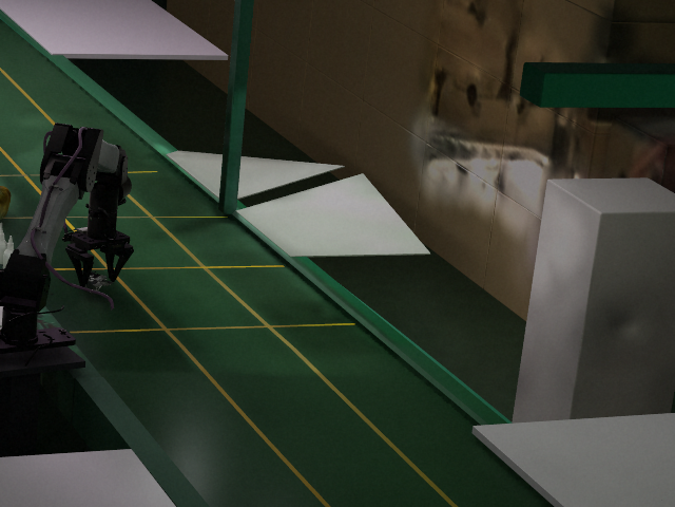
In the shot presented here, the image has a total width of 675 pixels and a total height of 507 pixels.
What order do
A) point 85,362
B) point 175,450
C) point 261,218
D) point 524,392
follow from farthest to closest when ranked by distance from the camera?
point 524,392 → point 261,218 → point 85,362 → point 175,450

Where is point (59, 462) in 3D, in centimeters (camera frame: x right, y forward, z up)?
(-45.1, 361.6, -33.8)

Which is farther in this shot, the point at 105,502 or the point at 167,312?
the point at 167,312

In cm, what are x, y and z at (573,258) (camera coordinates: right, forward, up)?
(58.3, 551.4, -1.2)

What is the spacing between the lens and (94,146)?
4141mm

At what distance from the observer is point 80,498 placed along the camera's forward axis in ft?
11.467

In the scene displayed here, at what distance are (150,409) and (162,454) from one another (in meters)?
0.219

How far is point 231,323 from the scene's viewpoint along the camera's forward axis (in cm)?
439.4

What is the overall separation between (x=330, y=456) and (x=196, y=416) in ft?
0.869

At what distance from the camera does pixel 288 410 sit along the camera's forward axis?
13.120 feet

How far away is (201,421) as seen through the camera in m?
3.904

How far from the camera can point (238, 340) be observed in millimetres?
4309

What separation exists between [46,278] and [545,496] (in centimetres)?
97.2

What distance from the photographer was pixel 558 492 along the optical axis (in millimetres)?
3723

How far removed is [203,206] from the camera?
5.115 m

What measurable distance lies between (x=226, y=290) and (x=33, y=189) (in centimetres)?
73.1

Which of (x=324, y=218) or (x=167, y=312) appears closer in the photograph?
(x=167, y=312)

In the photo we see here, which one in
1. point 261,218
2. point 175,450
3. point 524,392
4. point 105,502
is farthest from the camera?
point 524,392

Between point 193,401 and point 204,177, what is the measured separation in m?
1.352

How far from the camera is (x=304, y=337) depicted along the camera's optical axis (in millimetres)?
4366

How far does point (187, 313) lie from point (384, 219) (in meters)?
0.821

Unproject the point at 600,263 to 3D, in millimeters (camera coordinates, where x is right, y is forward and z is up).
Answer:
(642, 5435, -24)

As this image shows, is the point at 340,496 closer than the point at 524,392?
Yes
